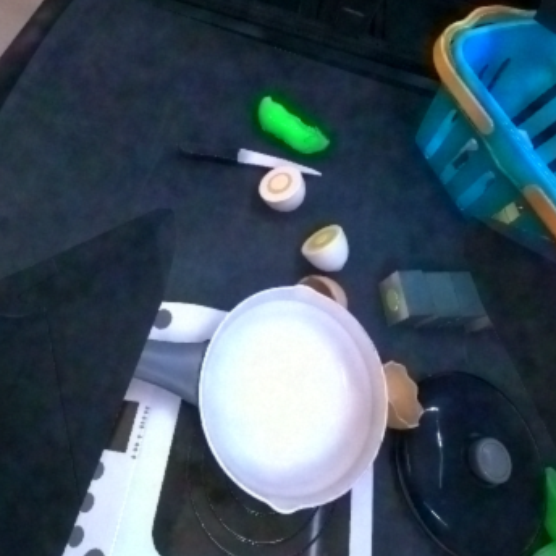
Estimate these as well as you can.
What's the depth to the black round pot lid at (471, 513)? Estimated at 35.7 cm.
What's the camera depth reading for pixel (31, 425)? Approximately 6.5 cm.
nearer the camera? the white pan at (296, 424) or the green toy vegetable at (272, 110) That's the white pan.
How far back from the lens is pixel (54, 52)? Its depth is about 39.5 cm.
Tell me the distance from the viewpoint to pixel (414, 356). Roughly 39.8 cm.
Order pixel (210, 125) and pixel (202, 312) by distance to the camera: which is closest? Should be pixel (202, 312).
